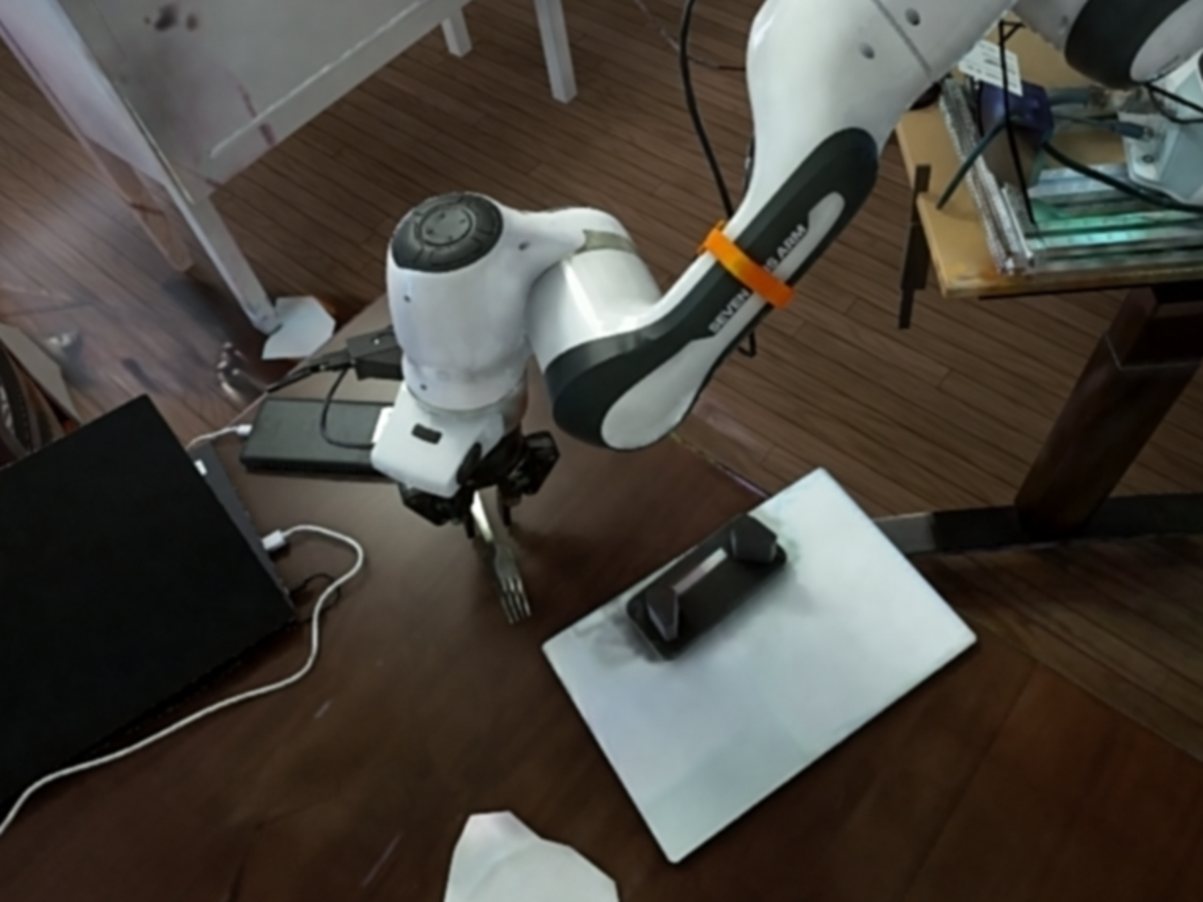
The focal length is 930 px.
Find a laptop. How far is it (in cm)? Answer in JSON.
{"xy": [114, 597], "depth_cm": 75.6}
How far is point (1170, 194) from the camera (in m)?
0.941
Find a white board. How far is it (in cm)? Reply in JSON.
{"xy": [764, 646], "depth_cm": 76.8}
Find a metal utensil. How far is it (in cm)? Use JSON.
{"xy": [496, 562], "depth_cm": 83.2}
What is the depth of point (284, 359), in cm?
199.0
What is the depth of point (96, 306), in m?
2.127
